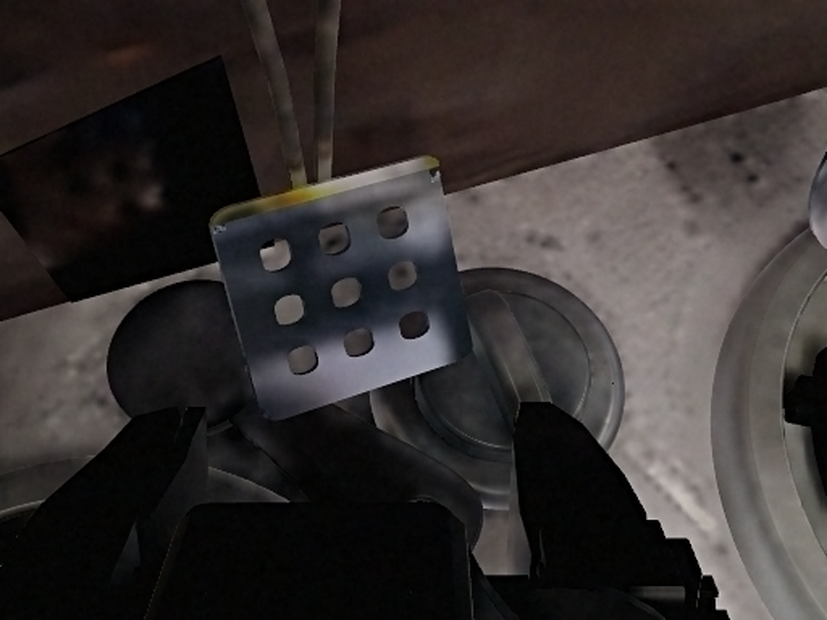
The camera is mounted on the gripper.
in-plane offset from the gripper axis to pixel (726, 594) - Right by 7.1 centimeters, down by 3.8 centimeters.
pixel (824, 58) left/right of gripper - Right.
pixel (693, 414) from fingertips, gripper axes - Right by 7.0 centimeters, down by 1.4 centimeters, forward by 3.5 centimeters.
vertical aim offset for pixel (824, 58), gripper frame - Up by 5.0 centimeters.
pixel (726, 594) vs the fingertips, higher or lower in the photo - Lower.
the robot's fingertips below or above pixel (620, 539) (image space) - Above.
